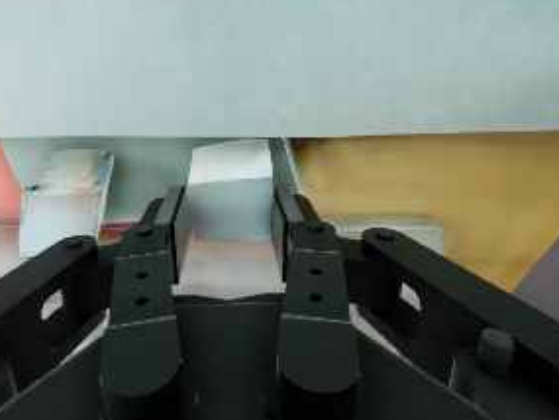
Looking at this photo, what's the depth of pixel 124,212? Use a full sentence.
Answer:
Pixel 124,212 lies at roughly 17.2 cm from the camera.
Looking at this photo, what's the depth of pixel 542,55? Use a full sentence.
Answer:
Pixel 542,55 lies at roughly 13.8 cm from the camera.
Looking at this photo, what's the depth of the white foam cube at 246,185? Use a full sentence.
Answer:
The white foam cube at 246,185 lies at roughly 13.9 cm from the camera.
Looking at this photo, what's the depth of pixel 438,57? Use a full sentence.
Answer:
Pixel 438,57 lies at roughly 13.3 cm from the camera.
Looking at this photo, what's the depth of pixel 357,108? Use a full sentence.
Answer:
Pixel 357,108 lies at roughly 14.2 cm from the camera.
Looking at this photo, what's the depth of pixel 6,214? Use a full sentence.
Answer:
Pixel 6,214 lies at roughly 17.0 cm from the camera.
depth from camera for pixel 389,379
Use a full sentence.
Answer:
From the lens, pixel 389,379 is about 7.2 cm away.
